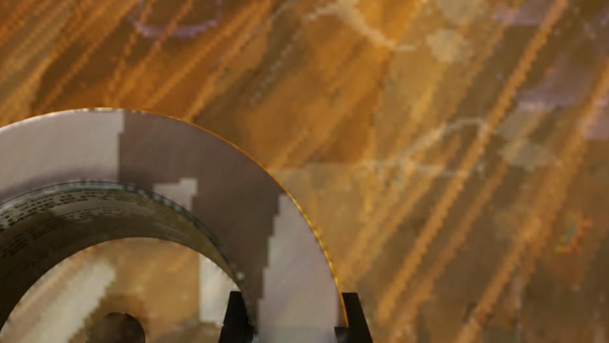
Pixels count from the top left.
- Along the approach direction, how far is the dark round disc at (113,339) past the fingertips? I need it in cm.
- 4.9 centimeters
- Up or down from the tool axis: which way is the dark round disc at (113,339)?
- down
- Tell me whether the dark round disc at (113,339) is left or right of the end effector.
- left
